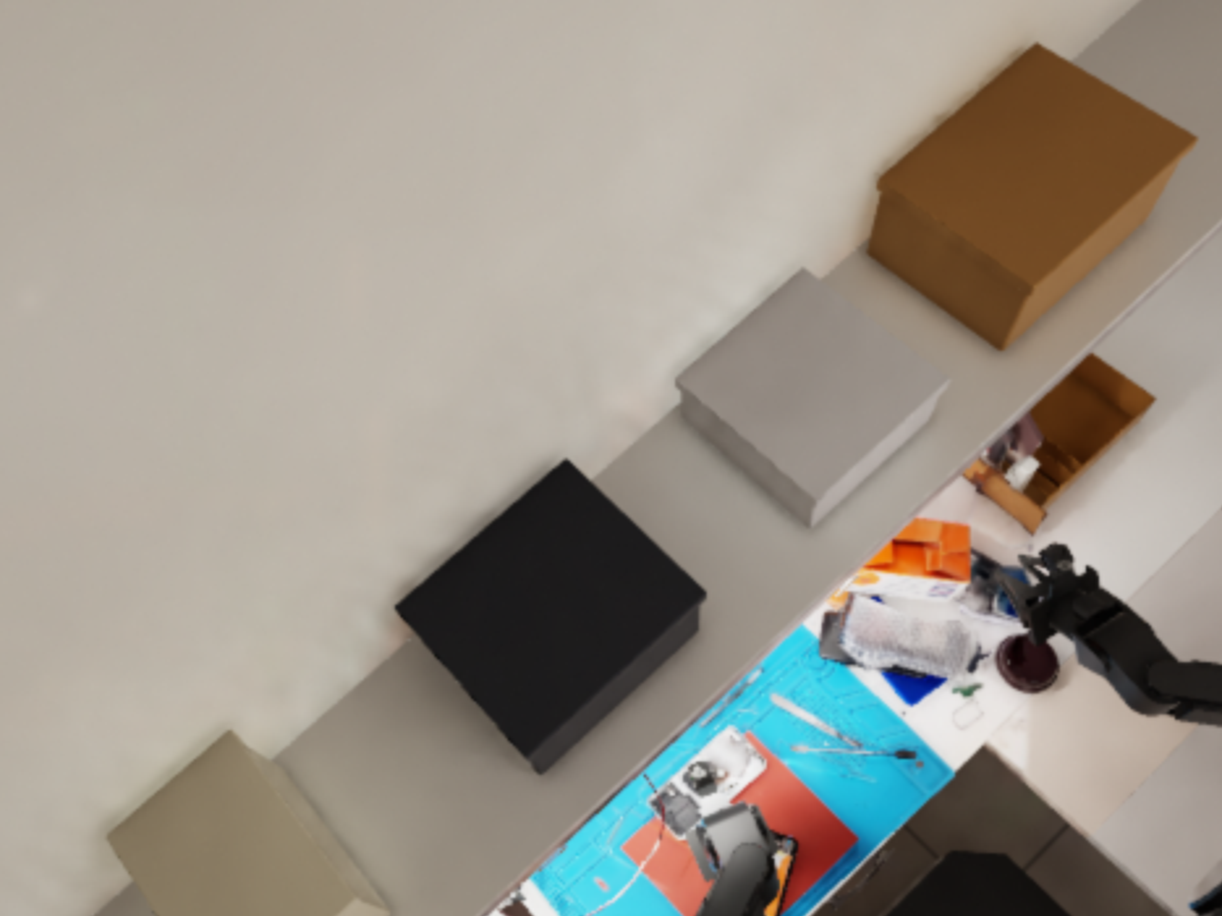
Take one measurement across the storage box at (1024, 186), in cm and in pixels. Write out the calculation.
Actual size ≈ 24.4 cm
Opposite edges: (955, 111), (1096, 264)
Size in the image = √((1096 - 955)² + (264 - 111)²) = 208 px
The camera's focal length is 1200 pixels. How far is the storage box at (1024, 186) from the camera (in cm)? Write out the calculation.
Depth = focal length × actual size / size in the image = 1200 × 24.4 / 208 = 140.8 cm
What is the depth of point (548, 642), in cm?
122.6
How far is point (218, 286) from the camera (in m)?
0.77
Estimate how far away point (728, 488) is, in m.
1.41
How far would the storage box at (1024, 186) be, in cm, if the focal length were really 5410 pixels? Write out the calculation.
Depth = focal length × actual size / size in the image = 5410 × 24.4 / 208 = 634.6 cm
